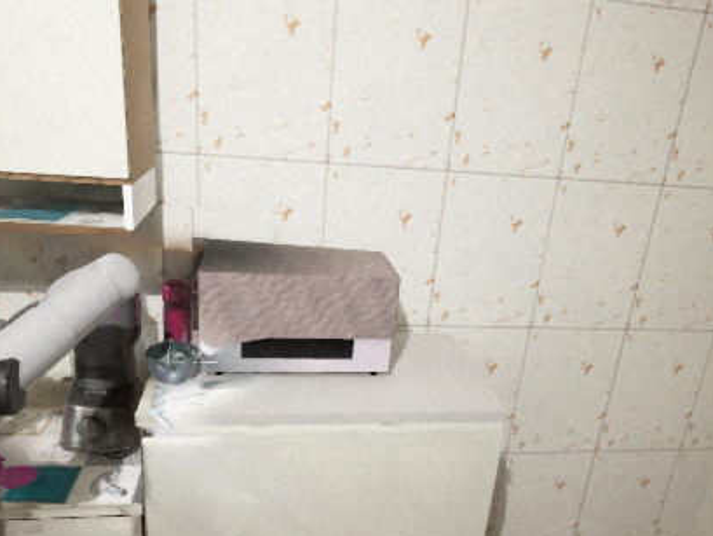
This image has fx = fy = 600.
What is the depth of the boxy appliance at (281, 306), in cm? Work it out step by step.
Real size ≈ 44.3 cm
Opposite edges: (199, 306), (397, 306)
Apparent size = 397 - 199 = 198 px
Distance from the camera = focal length * real size / apparent size = 600 * 44.3 / 198 = 134.2 cm
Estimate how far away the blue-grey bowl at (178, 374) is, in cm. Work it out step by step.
Real size ≈ 10.3 cm
Opposite edges: (150, 369), (196, 356)
Apparent size = sqrt((196 - 150)^2 + (369 - 356)^2) = 48 px
Distance from the camera = focal length * real size / apparent size = 600 * 10.3 / 48 = 128.8 cm
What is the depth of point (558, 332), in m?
1.867
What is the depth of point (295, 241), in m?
1.629
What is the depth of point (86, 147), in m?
1.168
